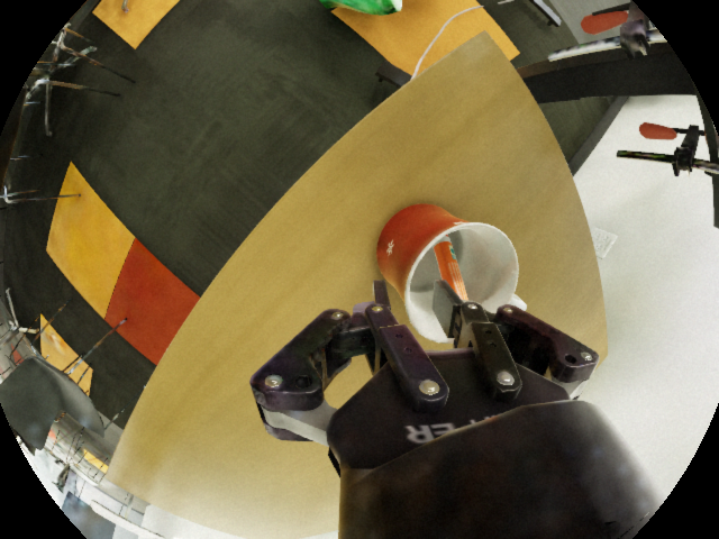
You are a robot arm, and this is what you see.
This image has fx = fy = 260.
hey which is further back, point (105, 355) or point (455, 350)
Point (105, 355)

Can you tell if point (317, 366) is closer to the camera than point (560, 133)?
Yes

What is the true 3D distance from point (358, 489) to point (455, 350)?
6.7 cm

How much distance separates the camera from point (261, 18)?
62.9 cm

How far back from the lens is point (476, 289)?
21.6 cm

